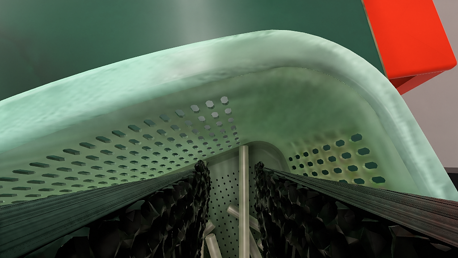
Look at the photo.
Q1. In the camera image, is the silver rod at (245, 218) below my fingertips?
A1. Yes.

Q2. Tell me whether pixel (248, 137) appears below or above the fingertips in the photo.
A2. Pixel (248, 137) appears above the fingertips in the photo.

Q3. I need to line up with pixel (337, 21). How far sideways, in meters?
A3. Looks like 0.091 m to the right.

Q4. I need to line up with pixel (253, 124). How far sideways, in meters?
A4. Looks like 0.012 m to the right.

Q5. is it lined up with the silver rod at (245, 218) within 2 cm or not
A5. no

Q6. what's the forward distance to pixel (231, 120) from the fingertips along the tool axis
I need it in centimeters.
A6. Pixel (231, 120): 6.5 cm.

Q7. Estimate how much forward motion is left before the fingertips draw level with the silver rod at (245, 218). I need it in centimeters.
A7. Looks like 1.5 cm.

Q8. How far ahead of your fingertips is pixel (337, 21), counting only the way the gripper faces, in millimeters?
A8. Looks like 99 mm.

